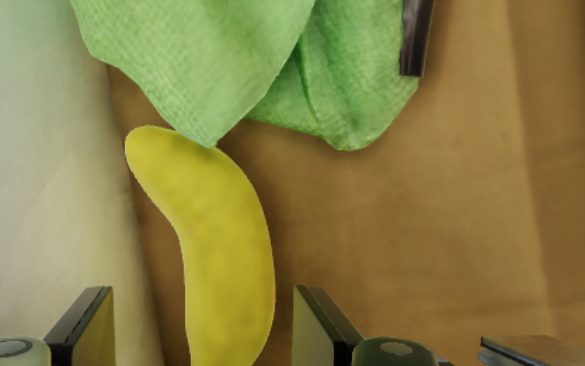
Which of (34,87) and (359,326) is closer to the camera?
(34,87)

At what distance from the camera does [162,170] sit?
14.5cm

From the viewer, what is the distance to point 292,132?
0.537ft

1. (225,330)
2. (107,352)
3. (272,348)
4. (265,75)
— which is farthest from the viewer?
(272,348)

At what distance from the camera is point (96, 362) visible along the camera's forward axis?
3.73 inches

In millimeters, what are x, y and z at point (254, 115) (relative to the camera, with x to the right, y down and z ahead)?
(-13, -21, 164)

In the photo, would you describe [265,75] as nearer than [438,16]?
Yes

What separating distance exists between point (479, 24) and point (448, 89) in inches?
0.72

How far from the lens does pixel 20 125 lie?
0.132m

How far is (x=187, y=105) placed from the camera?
0.119 meters

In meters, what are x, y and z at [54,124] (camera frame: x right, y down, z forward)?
(-0.074, -0.018, 0.148)

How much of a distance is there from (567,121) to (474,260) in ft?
0.145

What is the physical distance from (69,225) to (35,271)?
0.022m

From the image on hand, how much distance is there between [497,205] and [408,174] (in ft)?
0.083

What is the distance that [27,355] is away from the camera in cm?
6.5

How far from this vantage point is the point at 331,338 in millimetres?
85

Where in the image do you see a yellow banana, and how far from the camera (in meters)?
(220, 250), 0.146 meters

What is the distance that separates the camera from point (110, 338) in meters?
0.107
